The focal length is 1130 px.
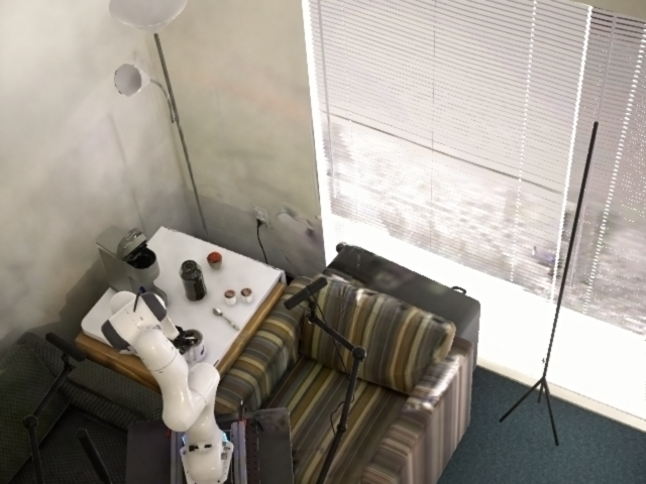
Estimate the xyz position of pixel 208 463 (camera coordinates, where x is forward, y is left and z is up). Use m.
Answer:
(3.832, 0.389, -0.753)

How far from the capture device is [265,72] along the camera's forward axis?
4.419 metres

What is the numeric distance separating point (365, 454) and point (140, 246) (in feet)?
3.833

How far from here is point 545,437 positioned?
481.0 cm

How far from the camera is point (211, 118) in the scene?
4809 mm

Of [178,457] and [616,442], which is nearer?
[178,457]

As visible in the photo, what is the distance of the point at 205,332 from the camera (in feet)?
14.602

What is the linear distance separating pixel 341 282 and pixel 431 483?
0.890m

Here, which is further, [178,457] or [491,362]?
[491,362]

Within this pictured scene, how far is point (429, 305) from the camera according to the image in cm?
470.6

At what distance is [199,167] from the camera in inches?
201.39

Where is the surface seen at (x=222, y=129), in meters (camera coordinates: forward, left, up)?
(4.824, 0.430, 0.481)

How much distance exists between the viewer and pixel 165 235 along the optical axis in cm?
481.2

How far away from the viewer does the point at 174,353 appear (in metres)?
3.572

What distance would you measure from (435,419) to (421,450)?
126mm

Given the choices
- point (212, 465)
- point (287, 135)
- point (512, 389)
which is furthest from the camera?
point (512, 389)

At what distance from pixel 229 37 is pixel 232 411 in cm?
144.3
